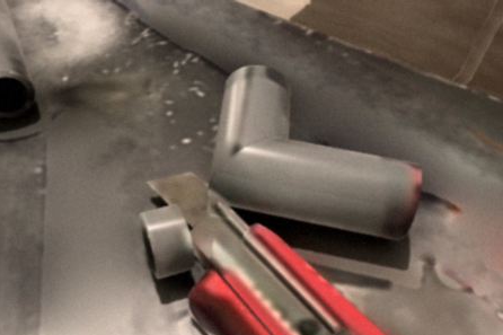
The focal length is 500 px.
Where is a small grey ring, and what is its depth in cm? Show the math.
Pixel: (171, 257)
Opposite edges: (158, 208), (177, 273)
Size in the image = sqrt((177 - 158)^2 + (273 - 208)^2) = 68 px
True size ≈ 2.0 cm
Depth = focal length * true size / size in the image = 500 * 2.0 / 68 = 14.7 cm
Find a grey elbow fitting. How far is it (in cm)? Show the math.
Pixel: (371, 181)
Opposite edges: (217, 130), (421, 172)
Size in the image = sqrt((421 - 217)^2 + (172 - 130)^2) = 208 px
True size ≈ 6.8 cm
Depth = focal length * true size / size in the image = 500 * 6.8 / 208 = 16.3 cm
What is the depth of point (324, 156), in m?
0.160
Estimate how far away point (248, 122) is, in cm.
16.9
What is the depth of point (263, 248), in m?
0.157
